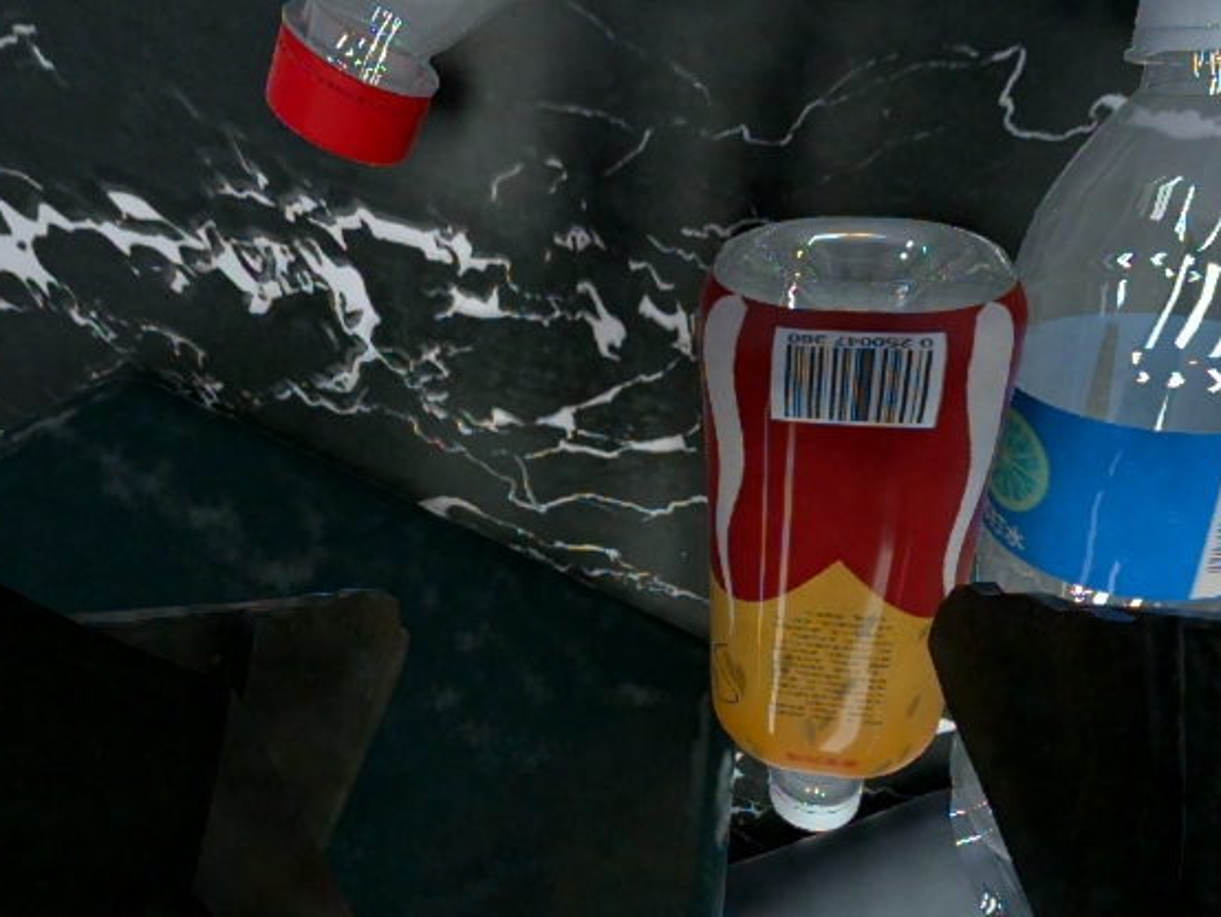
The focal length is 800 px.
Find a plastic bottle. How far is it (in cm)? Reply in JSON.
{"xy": [847, 327], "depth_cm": 14.9}
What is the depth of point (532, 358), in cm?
24.1
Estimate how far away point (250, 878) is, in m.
0.02
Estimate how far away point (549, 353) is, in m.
0.24
